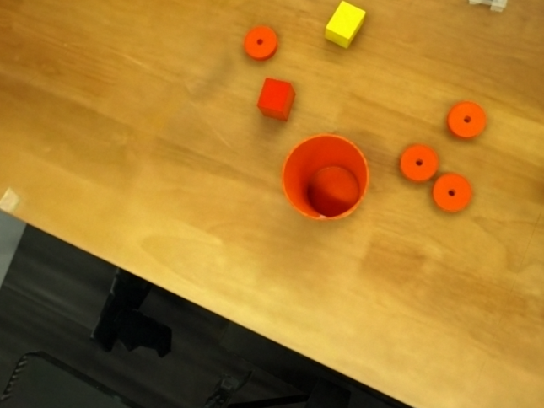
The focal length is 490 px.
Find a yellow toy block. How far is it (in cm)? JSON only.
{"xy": [336, 30], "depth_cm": 51.4}
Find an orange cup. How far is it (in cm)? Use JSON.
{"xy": [329, 172], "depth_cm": 51.5}
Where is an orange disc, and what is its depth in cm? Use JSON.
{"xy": [444, 200], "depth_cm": 48.4}
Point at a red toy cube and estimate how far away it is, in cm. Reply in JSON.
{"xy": [273, 89], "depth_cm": 50.9}
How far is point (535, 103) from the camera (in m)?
0.496
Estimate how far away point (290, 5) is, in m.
0.558
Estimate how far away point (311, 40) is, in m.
0.547
